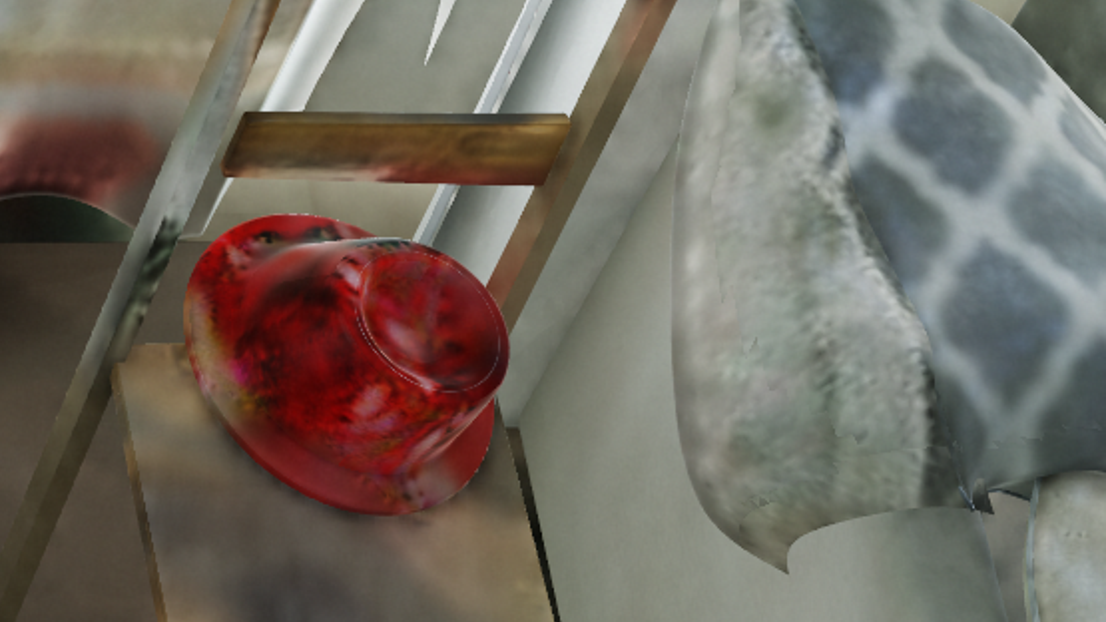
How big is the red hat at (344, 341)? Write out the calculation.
True span ≈ 17.6 cm
Endpoints: (302, 494), (374, 233)
Span in pixels = √((374 − 302)² + (494 − 233)²) = 271 px
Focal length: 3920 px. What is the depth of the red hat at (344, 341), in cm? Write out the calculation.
Depth = focal length × true span / span in pixels = 3920 × 17.6 / 271 = 254.6 cm
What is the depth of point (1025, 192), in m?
2.36
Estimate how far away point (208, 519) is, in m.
2.52
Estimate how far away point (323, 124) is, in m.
2.48
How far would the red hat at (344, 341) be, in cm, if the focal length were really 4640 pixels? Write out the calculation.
Depth = focal length × true span / span in pixels = 4640 × 17.6 / 271 = 301.3 cm
